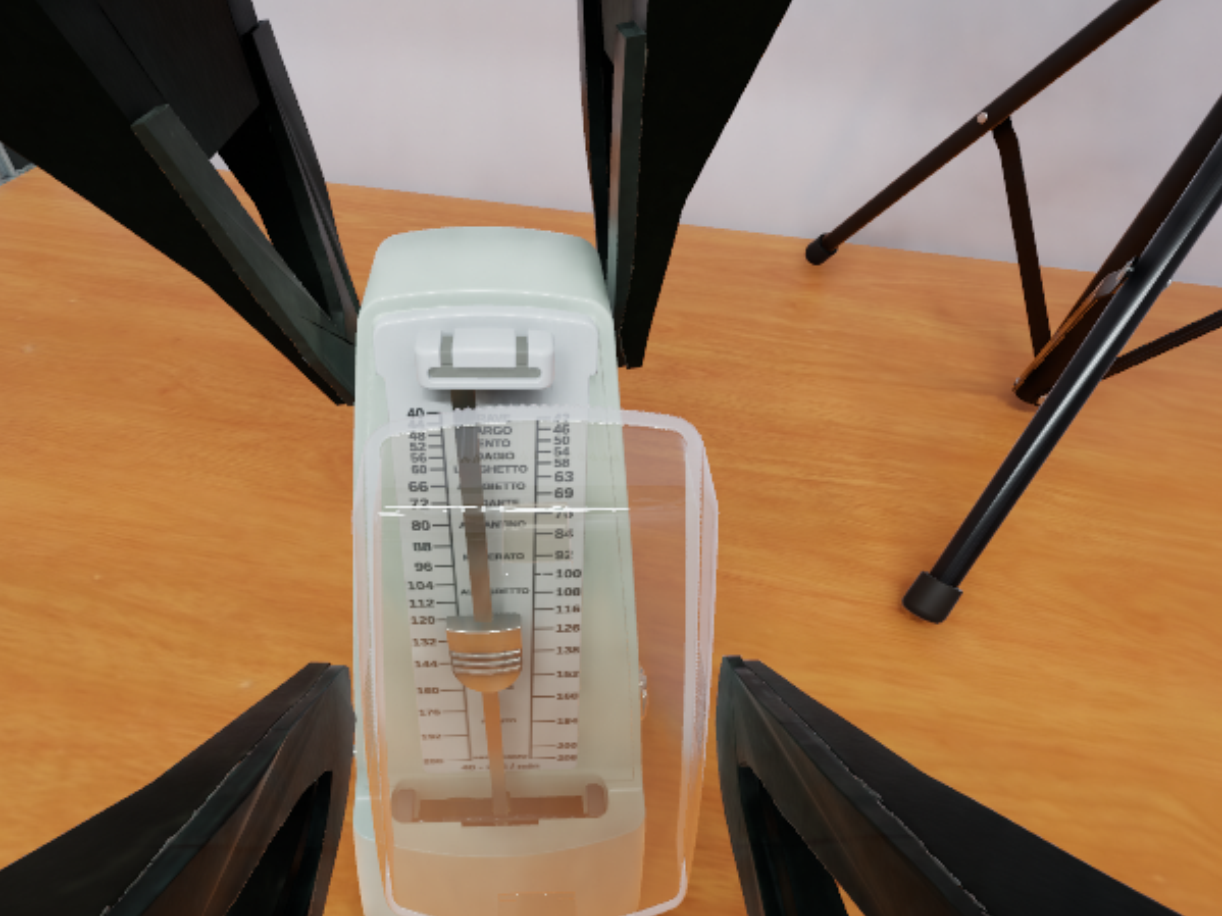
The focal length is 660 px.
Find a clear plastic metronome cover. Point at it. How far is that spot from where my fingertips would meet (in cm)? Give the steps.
Where the fingertips would meet: at (536, 698), depth ≈ 9.8 cm
Clear plastic metronome cover: at (513, 723), depth ≈ 8.4 cm
Forward = object depth - fingertip depth = 8.4 - 9.8 = -1.4 cm
Right of the fingertips ≈ -0.3 cm
Down from the fingertips ≈ 0.0 cm
Distance = √(forward² + right² + down²) = √((-1.4)² + (-0.3)² + 0.0²) = 1.4 cm
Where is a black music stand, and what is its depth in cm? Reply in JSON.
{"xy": [1082, 358], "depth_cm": 26.0}
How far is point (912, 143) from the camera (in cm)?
50.6
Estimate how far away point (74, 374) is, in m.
0.41
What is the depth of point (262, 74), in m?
0.10
